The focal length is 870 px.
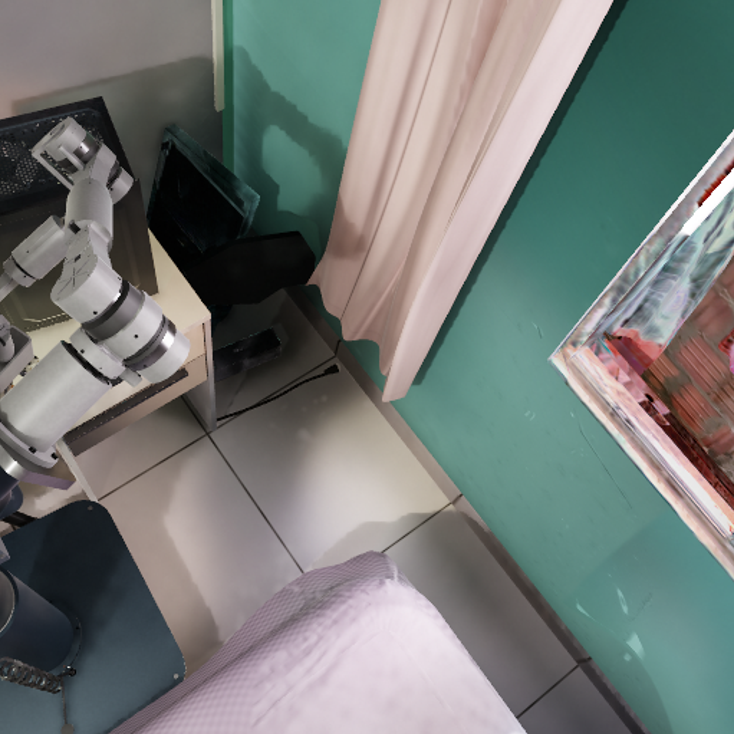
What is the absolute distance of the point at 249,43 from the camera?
2.04m

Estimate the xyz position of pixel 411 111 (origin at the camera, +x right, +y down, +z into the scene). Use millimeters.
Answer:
(74, -420, 1441)

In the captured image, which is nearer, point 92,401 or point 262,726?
point 92,401

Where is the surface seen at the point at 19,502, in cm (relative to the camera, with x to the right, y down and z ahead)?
(-76.4, 29.8, 191.7)

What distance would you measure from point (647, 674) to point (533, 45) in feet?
5.32

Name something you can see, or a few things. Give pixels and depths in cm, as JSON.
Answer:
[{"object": "desk drawer", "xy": [128, 411], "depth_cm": 201.1}]

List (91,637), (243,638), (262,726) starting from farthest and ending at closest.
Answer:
(91,637) > (243,638) > (262,726)

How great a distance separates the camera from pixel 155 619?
2051 mm

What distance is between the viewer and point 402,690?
1652 millimetres

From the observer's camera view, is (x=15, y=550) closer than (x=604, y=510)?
No

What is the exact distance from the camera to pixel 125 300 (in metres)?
1.03

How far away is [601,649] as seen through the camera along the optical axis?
2237 mm

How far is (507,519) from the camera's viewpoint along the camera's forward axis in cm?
228.2

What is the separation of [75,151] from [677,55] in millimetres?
829

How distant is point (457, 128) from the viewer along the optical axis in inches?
53.35

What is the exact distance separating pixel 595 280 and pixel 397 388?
0.70 meters

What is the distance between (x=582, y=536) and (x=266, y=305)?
1.24 metres

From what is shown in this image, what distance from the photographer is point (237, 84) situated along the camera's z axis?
221.6 cm
